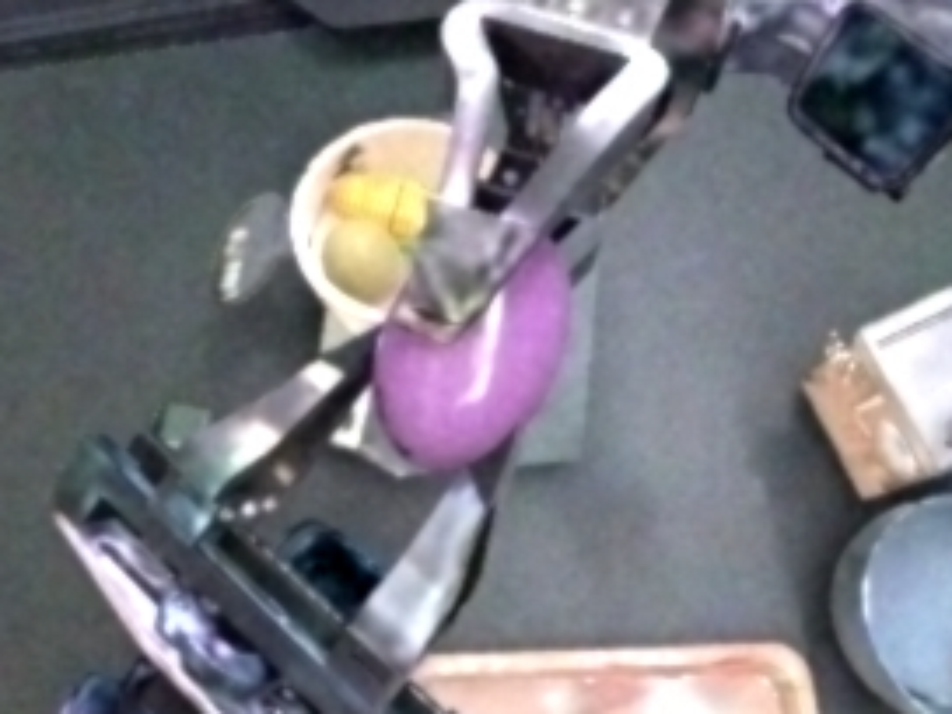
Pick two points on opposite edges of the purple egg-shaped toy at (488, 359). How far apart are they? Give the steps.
Actual span ≈ 5.2 cm
Opposite edges: (375, 393), (569, 335)
Apparent span = √((569 − 375)² + (393 − 335)²) = 202 px
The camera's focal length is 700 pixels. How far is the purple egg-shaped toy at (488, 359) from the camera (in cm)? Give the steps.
Depth = focal length × actual span ÷ apparent span = 700 × 5.2 ÷ 202 = 18.0 cm
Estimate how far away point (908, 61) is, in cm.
19.1
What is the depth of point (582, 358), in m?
0.41
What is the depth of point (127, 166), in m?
0.51
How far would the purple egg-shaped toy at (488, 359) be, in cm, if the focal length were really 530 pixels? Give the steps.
Depth = focal length × actual span ÷ apparent span = 530 × 5.2 ÷ 202 = 13.6 cm
